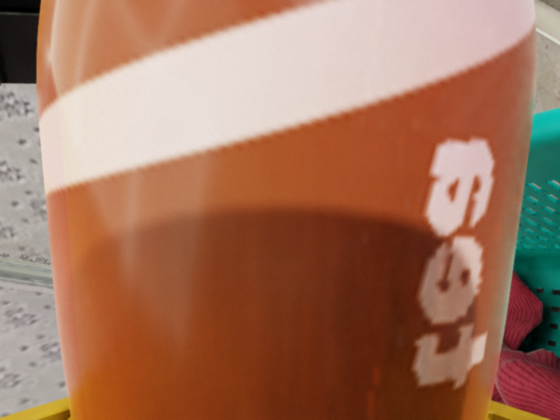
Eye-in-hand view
Okay, how far behind point (x=487, y=9) does point (x=527, y=234) sit?

Approx. 212mm.

Measure the straight-line distance from point (x=399, y=273) to point (x=141, y=115).

Approx. 25mm.

Is the separation between point (x=399, y=273) and the camera under 80mm? Answer yes or no.

Yes.

Estimate depth: point (x=141, y=115).

Approx. 42mm.

Work out whether point (x=501, y=418) or point (x=26, y=306) is the more distant one.

Point (x=26, y=306).

